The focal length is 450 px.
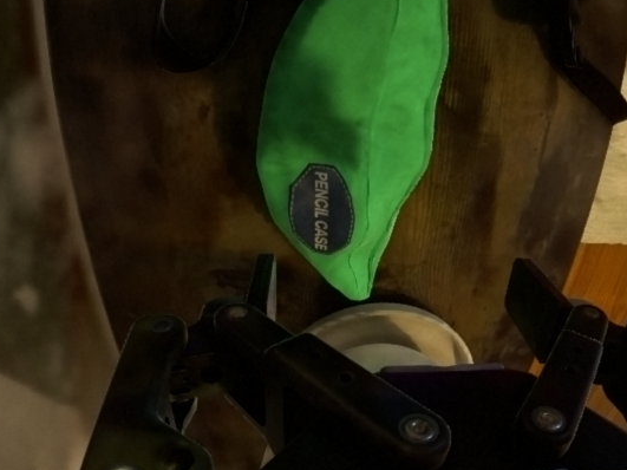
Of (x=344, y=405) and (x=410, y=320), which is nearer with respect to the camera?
(x=344, y=405)

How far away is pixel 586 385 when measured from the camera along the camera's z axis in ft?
0.256

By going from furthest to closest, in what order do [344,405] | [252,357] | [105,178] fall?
[105,178] → [252,357] → [344,405]

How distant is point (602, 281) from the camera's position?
4.052 feet

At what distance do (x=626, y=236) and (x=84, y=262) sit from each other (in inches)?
54.63

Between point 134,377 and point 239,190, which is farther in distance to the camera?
point 239,190

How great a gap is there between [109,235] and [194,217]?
6.4cm

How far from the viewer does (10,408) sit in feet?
0.712

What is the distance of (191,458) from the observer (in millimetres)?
70

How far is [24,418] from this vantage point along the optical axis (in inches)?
9.06

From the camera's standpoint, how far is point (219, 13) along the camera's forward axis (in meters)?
0.218

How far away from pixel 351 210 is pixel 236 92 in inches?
3.71

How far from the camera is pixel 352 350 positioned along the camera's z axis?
0.303m

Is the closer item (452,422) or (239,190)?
(452,422)

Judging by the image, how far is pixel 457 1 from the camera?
0.213 meters

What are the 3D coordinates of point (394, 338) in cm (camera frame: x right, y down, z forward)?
(6.0, 7.5, 32.1)

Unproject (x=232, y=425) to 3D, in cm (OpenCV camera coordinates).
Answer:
(-7.5, 17.5, 38.5)

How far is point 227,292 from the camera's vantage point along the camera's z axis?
30.8 centimetres

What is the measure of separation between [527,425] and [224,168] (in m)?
0.226

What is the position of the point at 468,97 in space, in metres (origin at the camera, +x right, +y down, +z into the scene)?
(0.088, -0.079, 0.240)

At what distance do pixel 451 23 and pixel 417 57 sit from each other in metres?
0.059

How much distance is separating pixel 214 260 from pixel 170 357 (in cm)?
20.2

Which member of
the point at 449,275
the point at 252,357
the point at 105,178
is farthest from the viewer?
the point at 449,275
